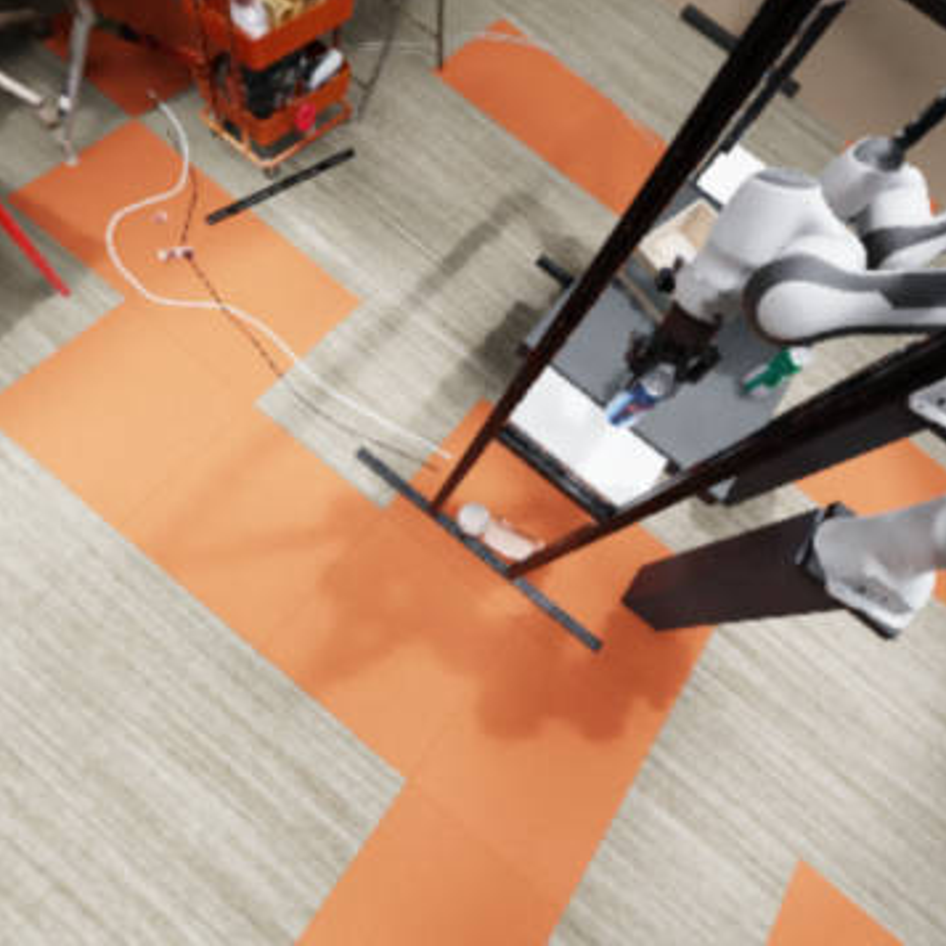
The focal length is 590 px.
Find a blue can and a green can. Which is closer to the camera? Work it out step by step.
Blue can: pixel (658, 377), depth ≈ 89.9 cm
Green can: pixel (788, 367), depth ≈ 109.7 cm
Compare the depths: 89.9 < 109.7
Closer: blue can
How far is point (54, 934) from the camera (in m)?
1.257
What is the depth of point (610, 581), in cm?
176.6
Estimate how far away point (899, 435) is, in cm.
134.6
